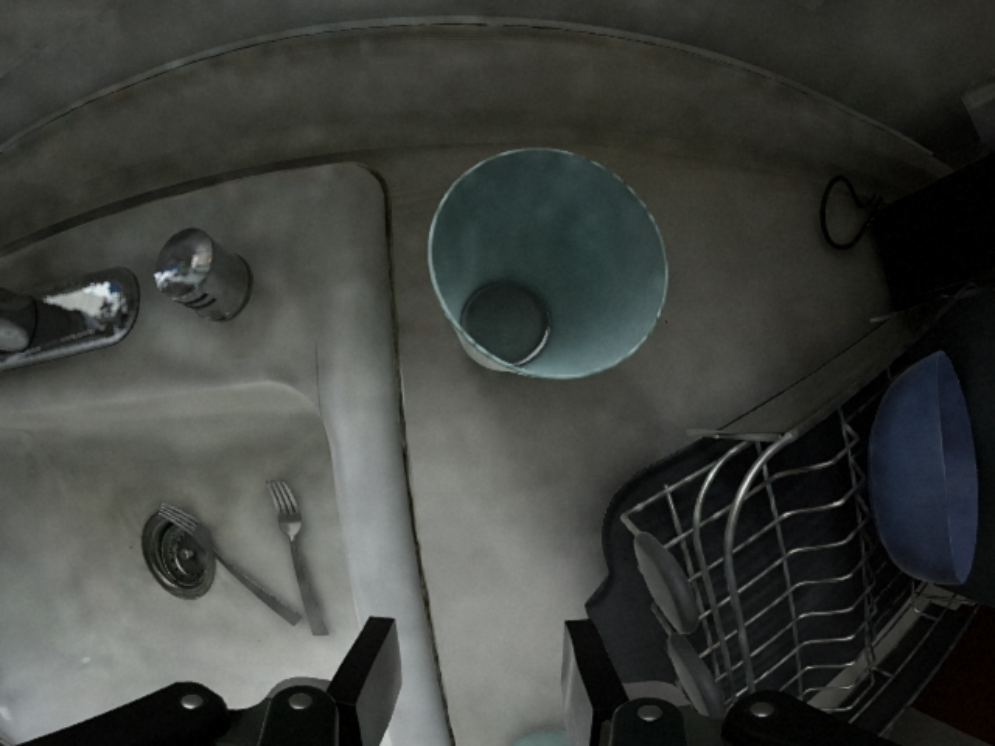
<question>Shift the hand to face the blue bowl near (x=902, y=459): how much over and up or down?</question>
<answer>The gripper is lined up with the blue bowl once it moves 0.25 m to the right and 0.03 m up.</answer>
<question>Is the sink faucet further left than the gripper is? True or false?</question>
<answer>True</answer>
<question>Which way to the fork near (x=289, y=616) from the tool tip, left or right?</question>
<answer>From the hand's current position, the fork near (x=289, y=616) is to the left.</answer>
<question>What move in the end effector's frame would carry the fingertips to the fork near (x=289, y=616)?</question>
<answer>The hand-frame displacement from the fingertips to the fork near (x=289, y=616) is 0.23 m to the left, 0.17 m down and 0.32 m forward.</answer>
